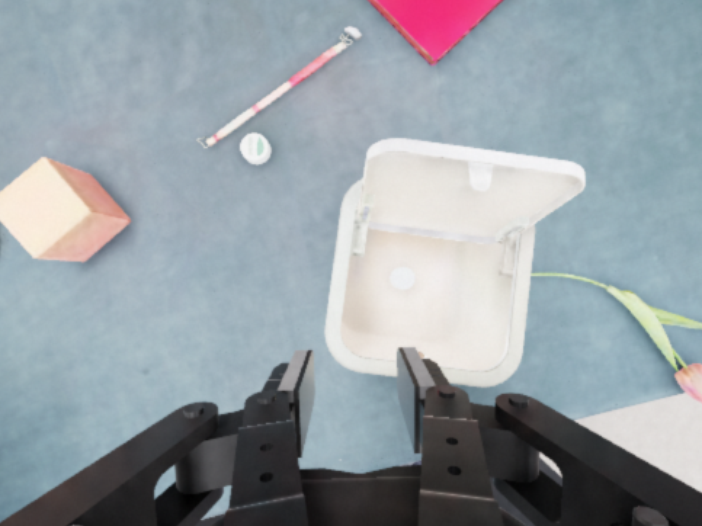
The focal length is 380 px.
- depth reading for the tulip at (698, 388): 15.4 in
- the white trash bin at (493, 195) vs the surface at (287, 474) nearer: the surface at (287, 474)
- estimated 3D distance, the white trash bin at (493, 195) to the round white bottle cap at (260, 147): 10.8 in
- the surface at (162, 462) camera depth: 3.3 in
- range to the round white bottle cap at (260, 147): 16.0 in
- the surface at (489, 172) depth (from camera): 7.3 in
